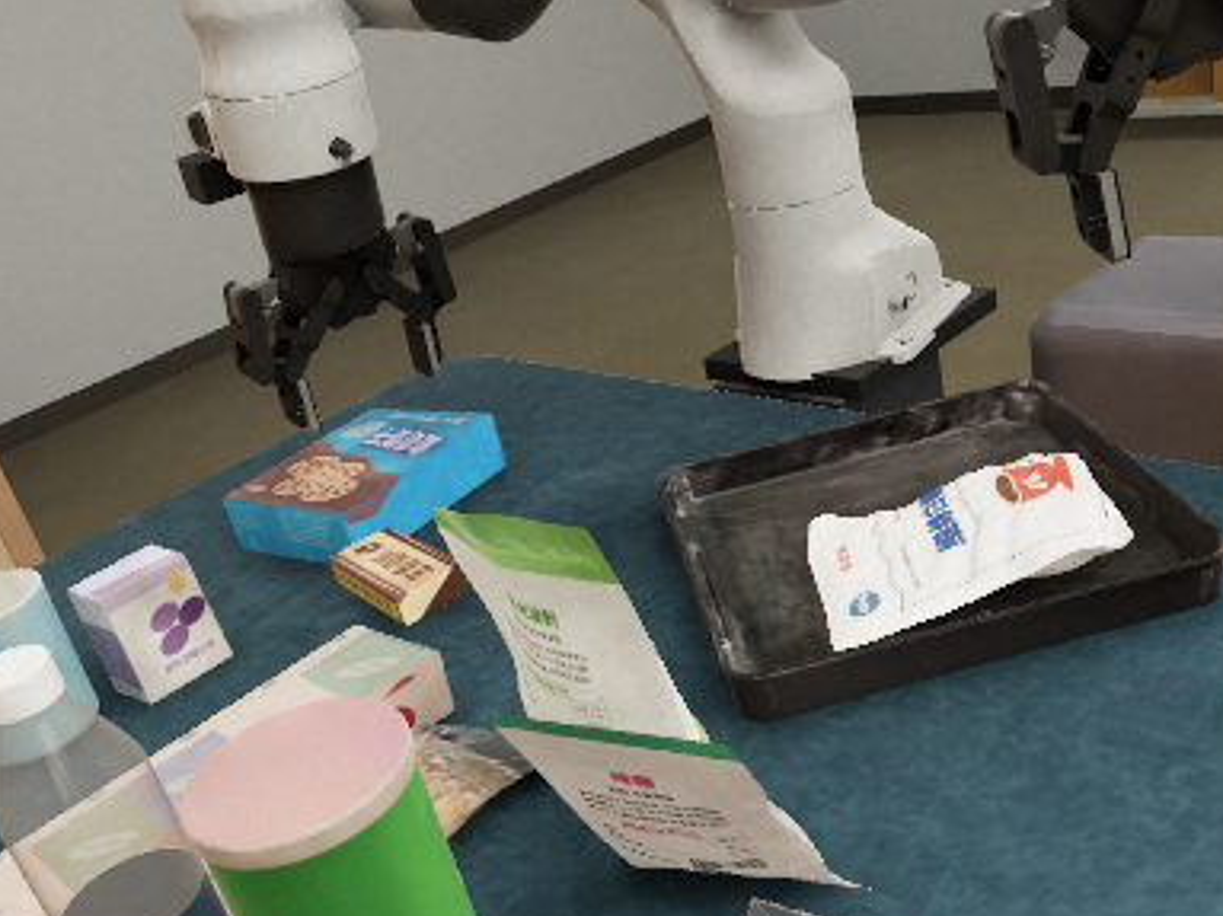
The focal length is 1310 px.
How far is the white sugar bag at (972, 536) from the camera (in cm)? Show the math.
Real size ≈ 17.4 cm
Edge pixels: (817, 588), (1104, 492)
Size in pixels = √((1104 - 817)² + (588 - 492)²) = 303 px
Distance = focal length · real size / size in pixels = 1310 · 17.4 / 303 = 75.2 cm
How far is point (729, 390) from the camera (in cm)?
114.1
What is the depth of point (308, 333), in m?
0.791
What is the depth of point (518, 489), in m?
1.042
